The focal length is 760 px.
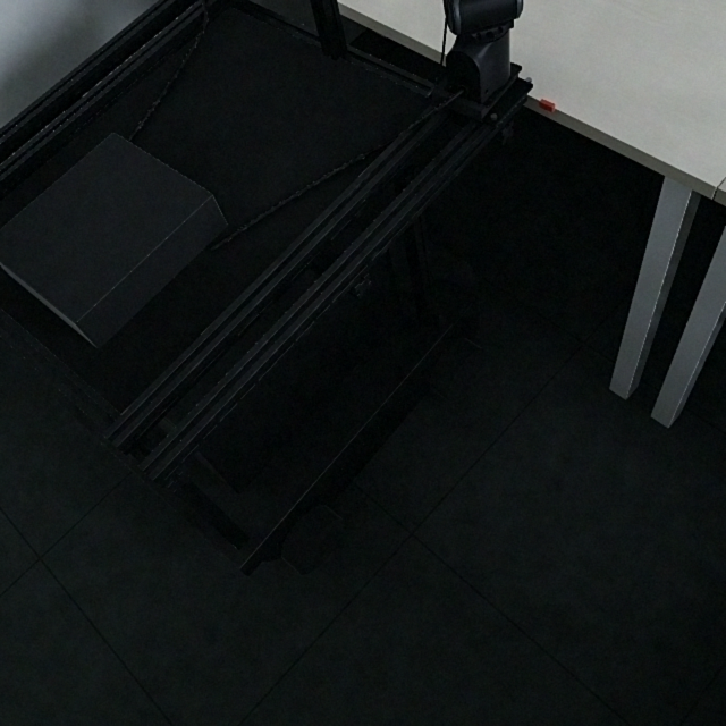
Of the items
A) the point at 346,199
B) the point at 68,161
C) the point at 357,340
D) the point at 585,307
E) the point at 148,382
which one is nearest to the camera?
the point at 148,382

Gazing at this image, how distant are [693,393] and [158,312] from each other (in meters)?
1.184

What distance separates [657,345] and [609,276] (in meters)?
0.215

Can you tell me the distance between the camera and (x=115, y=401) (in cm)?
100.9

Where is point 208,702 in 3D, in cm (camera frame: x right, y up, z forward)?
(-30.9, -67.9, 151.9)

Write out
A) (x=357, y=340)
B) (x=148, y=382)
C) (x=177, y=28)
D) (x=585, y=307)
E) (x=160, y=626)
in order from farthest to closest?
(x=585, y=307)
(x=160, y=626)
(x=357, y=340)
(x=177, y=28)
(x=148, y=382)

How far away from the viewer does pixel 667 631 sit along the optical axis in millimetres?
1447

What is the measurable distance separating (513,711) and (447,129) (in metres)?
1.510

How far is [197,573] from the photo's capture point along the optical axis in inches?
65.03

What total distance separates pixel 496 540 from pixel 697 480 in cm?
43.3

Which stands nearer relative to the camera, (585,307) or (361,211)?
(361,211)

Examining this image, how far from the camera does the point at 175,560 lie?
1674mm

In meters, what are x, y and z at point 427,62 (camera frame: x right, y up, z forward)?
(0.195, 0.911, 2.310)

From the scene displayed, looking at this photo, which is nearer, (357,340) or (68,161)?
(68,161)

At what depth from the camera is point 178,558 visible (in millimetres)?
1675

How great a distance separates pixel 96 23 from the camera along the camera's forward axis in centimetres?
177.4

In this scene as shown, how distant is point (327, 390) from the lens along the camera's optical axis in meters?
1.504

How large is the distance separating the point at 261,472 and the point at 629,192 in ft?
3.930

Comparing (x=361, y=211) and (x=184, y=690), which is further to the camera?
(x=184, y=690)

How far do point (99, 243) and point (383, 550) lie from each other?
2.922 feet

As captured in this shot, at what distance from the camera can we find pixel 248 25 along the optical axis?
1345mm

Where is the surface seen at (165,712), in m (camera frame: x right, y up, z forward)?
(-0.396, -0.701, 1.523)

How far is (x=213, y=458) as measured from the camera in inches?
51.47
